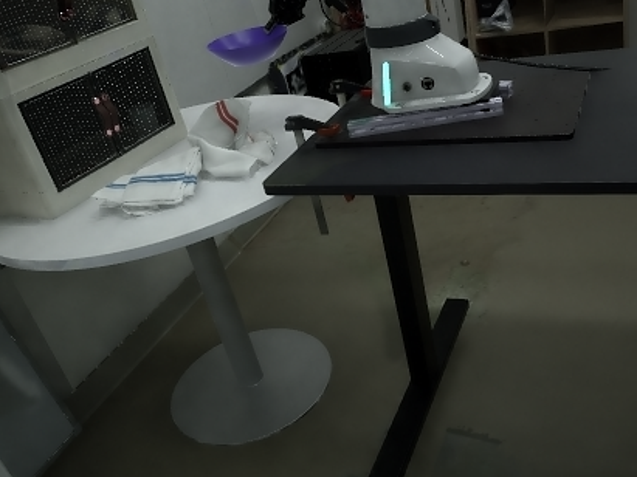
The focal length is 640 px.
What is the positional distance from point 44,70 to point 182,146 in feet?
1.29

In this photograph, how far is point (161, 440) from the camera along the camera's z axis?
181.9 cm

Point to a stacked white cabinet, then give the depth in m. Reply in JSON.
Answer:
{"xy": [89, 124], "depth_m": 1.483}

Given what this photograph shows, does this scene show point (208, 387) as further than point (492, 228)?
No

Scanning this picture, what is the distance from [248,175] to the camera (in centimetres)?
137.5

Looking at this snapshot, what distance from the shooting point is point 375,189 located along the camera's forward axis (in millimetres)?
996

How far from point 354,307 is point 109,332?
2.620 feet

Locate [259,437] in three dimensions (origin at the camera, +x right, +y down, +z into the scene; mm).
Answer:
(-158, 539, 1727)

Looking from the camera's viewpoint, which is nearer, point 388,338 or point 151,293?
point 388,338

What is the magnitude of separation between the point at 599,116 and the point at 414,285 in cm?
58.6

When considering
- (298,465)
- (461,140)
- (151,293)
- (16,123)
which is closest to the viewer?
(461,140)

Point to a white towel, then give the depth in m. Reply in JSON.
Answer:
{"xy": [157, 181], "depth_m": 1.373}

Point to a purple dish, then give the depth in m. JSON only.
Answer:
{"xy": [245, 51], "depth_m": 1.490}

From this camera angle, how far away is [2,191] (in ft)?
4.78

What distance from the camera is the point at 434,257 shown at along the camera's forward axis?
2.33 metres

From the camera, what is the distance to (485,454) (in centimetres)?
150.5

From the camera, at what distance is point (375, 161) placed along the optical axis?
42.16 inches

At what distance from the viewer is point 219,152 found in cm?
142.3

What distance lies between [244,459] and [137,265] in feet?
2.66

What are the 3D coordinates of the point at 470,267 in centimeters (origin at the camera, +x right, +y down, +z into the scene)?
(53.6, 10.1, 221.8)
